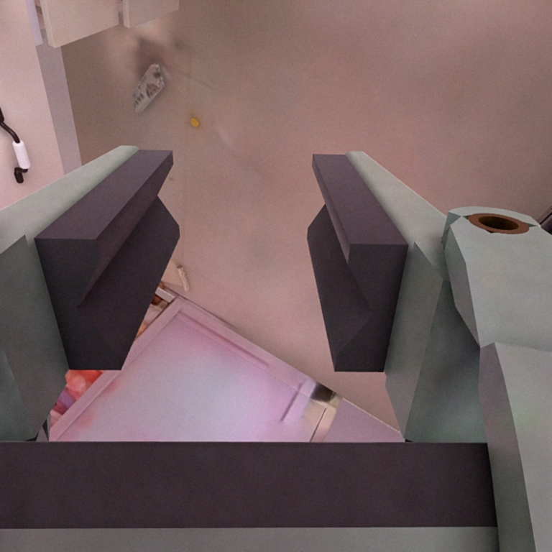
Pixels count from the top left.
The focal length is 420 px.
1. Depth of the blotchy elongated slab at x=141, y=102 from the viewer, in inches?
Around 47.5 in.
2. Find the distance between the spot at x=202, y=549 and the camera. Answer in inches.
The camera is 0.8 in from the spot at x=202, y=549.
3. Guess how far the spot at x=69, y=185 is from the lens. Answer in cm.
The camera is 6.8 cm from the spot at x=69, y=185.
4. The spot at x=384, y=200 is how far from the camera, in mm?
Somewhere near 67 mm.
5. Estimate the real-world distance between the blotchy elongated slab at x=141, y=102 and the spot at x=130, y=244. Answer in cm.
The distance is about 128.1 cm.
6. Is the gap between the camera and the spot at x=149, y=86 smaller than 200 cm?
Yes
